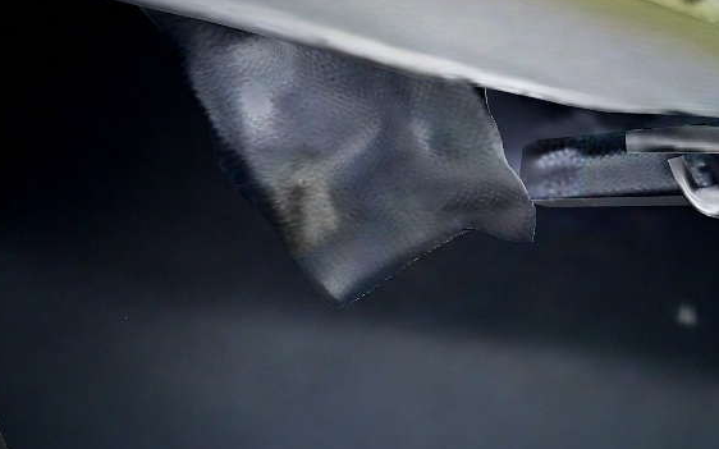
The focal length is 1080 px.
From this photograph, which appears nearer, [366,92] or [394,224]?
[366,92]

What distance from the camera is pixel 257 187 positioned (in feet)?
2.504

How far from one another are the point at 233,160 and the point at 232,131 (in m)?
0.020

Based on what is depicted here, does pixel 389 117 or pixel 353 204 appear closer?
pixel 389 117

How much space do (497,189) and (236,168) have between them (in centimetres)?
18.3

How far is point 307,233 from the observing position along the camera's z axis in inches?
31.26

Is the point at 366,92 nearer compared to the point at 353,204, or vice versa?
the point at 366,92

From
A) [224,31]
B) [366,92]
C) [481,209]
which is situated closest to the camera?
[366,92]

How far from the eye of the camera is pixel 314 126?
2.521ft

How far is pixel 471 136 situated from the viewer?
60.4 centimetres

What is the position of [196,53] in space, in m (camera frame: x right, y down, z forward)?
(-0.117, -0.123, 0.783)

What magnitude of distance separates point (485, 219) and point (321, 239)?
133mm

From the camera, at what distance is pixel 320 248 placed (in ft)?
2.582

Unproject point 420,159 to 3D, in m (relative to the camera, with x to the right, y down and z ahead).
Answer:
(0.038, -0.040, 0.669)

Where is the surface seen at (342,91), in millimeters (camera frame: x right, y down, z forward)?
(-11, -85, 690)

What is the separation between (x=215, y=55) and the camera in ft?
2.576

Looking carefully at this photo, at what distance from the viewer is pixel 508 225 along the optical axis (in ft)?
2.280

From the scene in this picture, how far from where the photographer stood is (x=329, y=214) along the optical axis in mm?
792

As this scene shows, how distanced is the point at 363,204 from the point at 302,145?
0.228 ft

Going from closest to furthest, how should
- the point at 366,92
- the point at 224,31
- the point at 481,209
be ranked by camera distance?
the point at 366,92 < the point at 481,209 < the point at 224,31

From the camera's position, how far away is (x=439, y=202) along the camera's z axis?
754 millimetres

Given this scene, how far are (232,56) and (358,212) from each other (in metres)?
0.145

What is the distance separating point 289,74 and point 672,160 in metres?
0.263
